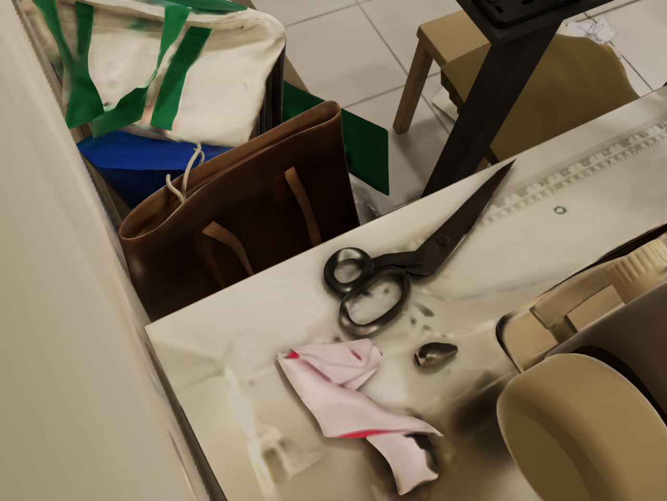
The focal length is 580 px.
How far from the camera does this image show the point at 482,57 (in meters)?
1.07

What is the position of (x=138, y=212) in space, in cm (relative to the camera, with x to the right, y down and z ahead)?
(-20.4, -4.0, 60.7)

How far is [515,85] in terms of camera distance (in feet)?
2.45

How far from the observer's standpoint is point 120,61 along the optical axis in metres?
0.75

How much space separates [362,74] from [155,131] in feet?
3.00

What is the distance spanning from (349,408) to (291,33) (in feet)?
4.43

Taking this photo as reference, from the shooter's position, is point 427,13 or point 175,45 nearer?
point 175,45

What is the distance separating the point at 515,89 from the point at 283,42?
0.31 meters

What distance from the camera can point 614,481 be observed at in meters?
0.22

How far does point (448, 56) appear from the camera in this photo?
114.1 centimetres

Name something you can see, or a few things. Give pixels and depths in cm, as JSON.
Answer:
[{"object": "pink cloth scrap", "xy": [344, 414], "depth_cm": 42.1}, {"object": "black scissors", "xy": [426, 260], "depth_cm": 48.1}]

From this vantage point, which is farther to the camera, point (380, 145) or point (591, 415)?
point (380, 145)

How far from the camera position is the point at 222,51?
29.30 inches

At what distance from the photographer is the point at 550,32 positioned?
0.67 metres

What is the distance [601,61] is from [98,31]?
0.83 m

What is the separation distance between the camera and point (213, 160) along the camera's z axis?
0.65m

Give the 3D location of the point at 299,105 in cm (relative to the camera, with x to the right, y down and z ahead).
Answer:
(-6.1, -26.3, 105.3)

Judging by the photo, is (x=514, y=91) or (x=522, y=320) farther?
(x=514, y=91)
